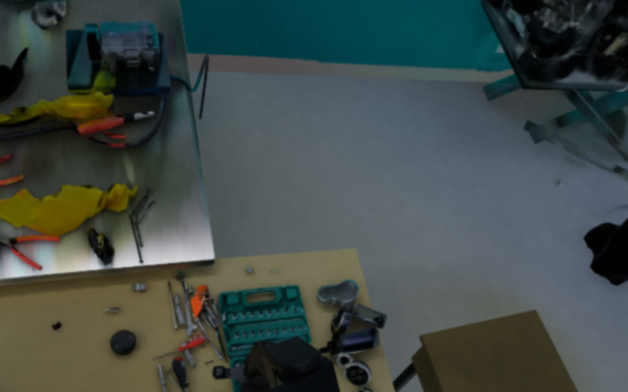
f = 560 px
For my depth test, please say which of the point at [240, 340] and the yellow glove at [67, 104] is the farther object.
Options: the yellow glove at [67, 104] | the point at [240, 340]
the yellow glove at [67, 104]
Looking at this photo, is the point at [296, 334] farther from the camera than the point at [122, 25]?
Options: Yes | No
No
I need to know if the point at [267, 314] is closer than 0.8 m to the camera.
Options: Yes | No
No
